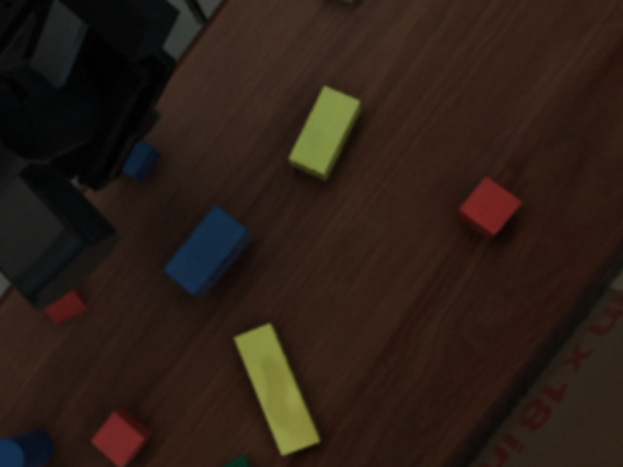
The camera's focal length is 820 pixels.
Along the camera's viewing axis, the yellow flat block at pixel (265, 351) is 609mm out.
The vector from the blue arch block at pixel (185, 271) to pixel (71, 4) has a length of 232mm.
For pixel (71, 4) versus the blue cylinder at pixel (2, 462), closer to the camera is pixel (71, 4).
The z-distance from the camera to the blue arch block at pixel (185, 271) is 573mm.
